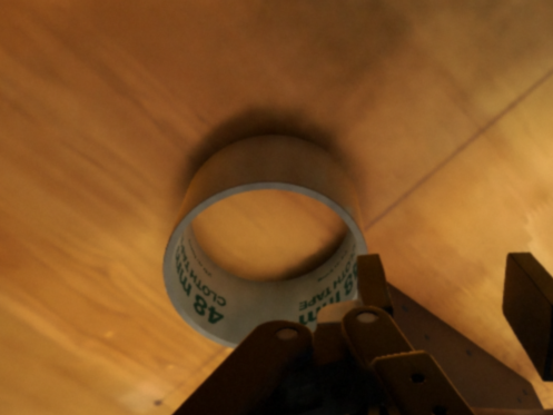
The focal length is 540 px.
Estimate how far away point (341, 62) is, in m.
0.230
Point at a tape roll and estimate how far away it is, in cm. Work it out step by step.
Position in the image: (250, 161)
Opposite edges: (163, 258), (361, 218)
Size in pixels = sqrt((361 - 163)^2 + (258 - 218)^2) = 202 px
Real size ≈ 8.1 cm
Distance = focal length * real size / size in pixels = 540 * 8.1 / 202 = 21.7 cm
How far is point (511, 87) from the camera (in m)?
0.241
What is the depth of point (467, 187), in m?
0.265
